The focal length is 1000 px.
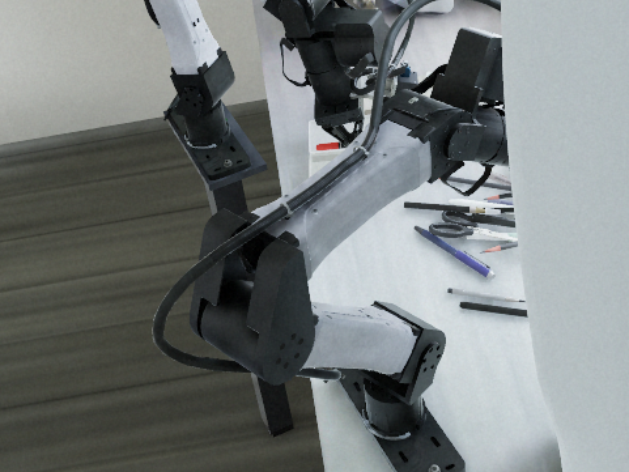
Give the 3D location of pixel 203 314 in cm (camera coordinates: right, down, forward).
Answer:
(-9.4, 6.6, 85.1)

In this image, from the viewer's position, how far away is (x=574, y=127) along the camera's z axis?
0.590 meters

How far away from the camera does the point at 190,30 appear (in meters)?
1.410

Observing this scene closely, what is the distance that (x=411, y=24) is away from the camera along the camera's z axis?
4.458ft

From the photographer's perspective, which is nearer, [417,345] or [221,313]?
[221,313]

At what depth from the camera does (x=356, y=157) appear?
864 mm

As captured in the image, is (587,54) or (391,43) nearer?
(587,54)

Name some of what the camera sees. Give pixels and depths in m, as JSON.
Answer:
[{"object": "black-handled scissors", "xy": [463, 229], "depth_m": 1.346}]

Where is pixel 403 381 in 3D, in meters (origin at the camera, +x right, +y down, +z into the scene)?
(0.091, 0.149, 1.036)

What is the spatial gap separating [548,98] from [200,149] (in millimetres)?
996

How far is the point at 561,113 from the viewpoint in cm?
59.5

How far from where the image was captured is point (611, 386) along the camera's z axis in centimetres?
67.9

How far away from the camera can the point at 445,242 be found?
1.343 metres

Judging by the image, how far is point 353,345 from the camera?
0.951 m

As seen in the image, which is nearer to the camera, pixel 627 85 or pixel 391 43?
pixel 627 85

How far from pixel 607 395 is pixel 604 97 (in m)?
0.232

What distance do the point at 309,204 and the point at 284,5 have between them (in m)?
0.520

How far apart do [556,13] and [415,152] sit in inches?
13.08
